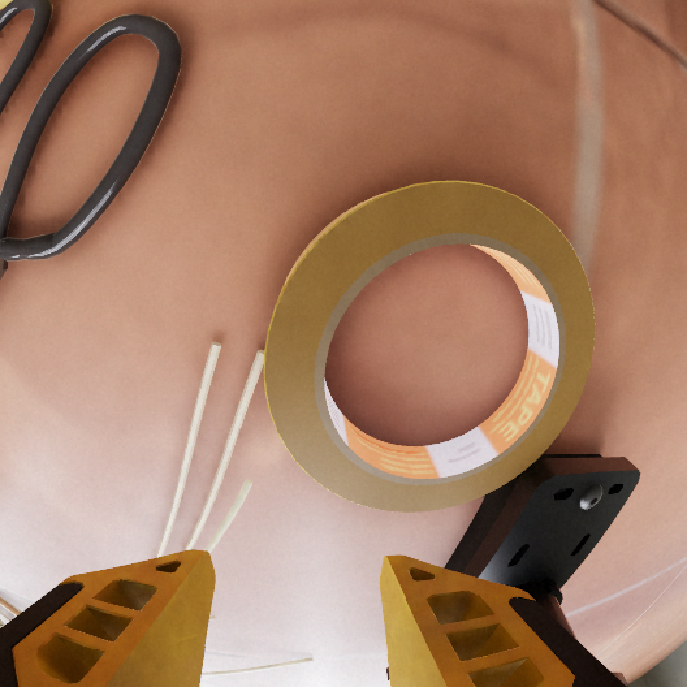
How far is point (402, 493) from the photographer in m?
0.115

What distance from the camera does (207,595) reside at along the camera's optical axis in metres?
0.074

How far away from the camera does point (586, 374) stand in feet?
0.351

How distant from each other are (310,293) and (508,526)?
0.370ft

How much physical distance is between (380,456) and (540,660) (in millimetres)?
86

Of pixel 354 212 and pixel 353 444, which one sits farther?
pixel 353 444

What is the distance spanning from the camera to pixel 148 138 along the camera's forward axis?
0.271ft

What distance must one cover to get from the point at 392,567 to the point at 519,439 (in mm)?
66

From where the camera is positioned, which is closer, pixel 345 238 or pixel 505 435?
pixel 345 238

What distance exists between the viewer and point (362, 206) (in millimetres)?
84

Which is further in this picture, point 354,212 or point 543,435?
point 543,435

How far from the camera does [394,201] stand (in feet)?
0.276

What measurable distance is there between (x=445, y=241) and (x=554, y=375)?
5.9cm

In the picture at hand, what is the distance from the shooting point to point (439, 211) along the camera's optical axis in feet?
0.282

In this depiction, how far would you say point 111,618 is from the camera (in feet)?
0.148

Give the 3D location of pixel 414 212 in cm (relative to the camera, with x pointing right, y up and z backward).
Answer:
(1.8, 3.2, -8.5)

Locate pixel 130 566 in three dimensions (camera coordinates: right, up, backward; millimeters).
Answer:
(-48, -51, -62)
